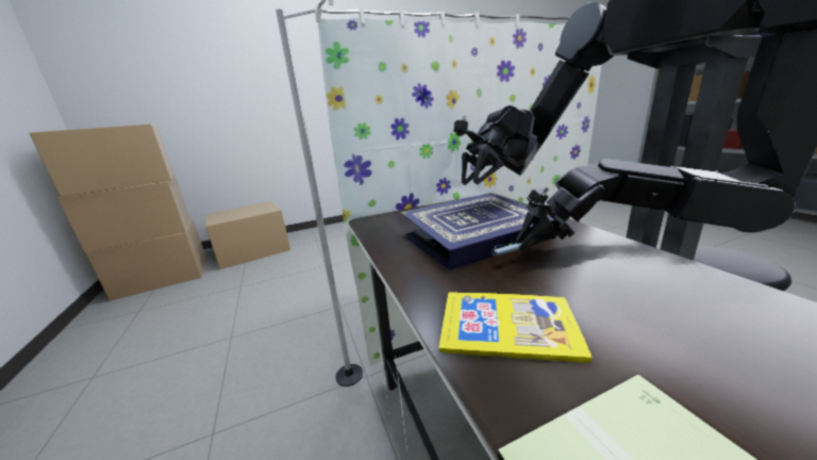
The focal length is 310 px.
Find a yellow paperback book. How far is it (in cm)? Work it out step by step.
Pixel: (512, 323)
Endpoints: (443, 321), (580, 330)
Span in the image = sqrt((580 - 443)^2 + (330 - 321)^2) = 137 px
Real span ≈ 20.5 cm
Depth = focal length * real span / span in the image = 310 * 20.5 / 137 = 46.4 cm
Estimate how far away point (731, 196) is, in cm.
56.5
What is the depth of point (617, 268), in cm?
64.0
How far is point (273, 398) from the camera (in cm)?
129.6
